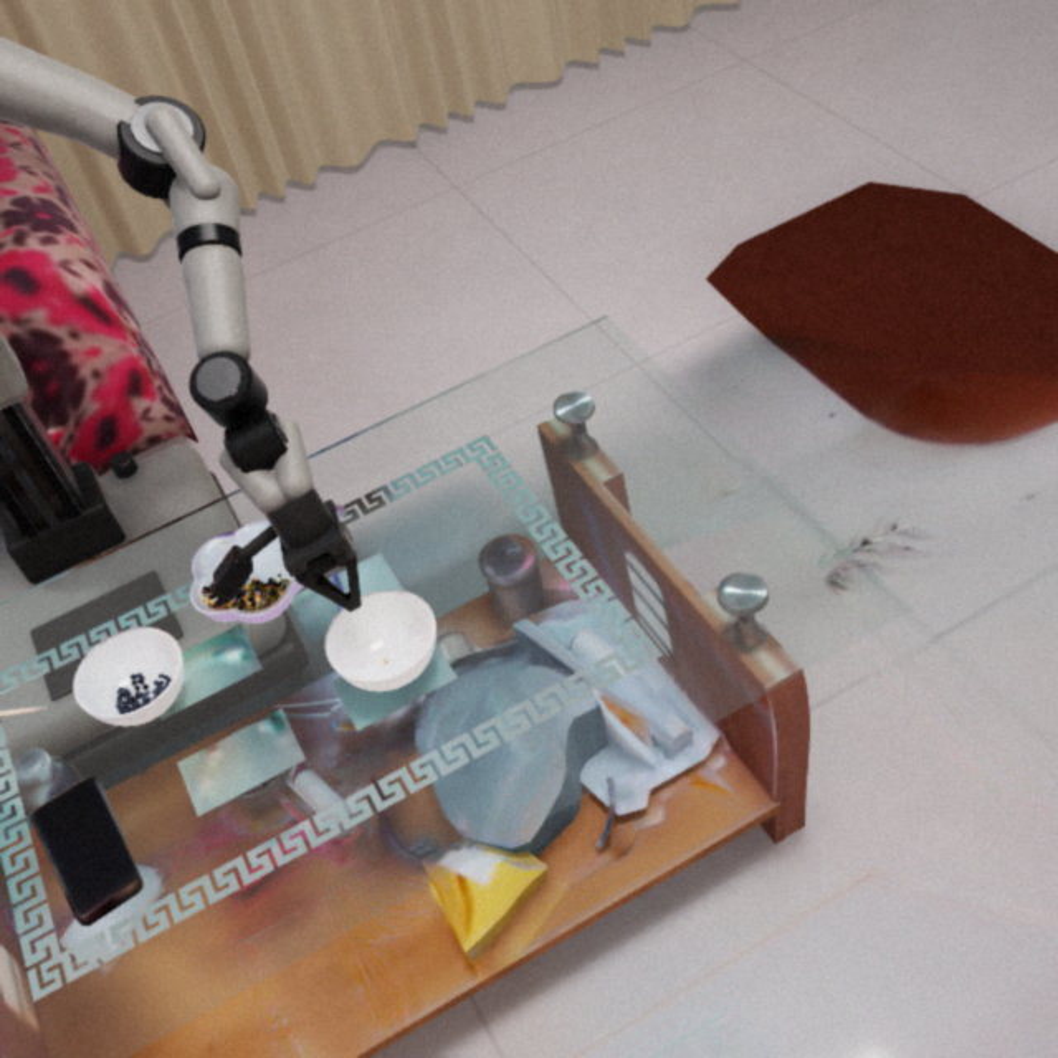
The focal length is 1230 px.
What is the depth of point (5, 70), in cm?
123.1
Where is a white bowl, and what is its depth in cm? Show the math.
Location: (397, 612)
Edge pixels: (326, 640), (436, 640)
Size in the image = 436 - 326 = 110 px
Physical size ≈ 12.3 cm
Depth = focal length · physical size / size in the image = 1230 · 12.3 / 110 = 137.5 cm
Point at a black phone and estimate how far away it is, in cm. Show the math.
Location: (86, 881)
Edge pixels: (52, 867), (123, 835)
Size in the image = √((123 - 52)² + (867 - 835)²) = 78 px
Physical size ≈ 7.4 cm
Depth = focal length · physical size / size in the image = 1230 · 7.4 / 78 = 116.7 cm
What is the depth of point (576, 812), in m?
1.568
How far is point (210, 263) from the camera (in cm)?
123.7
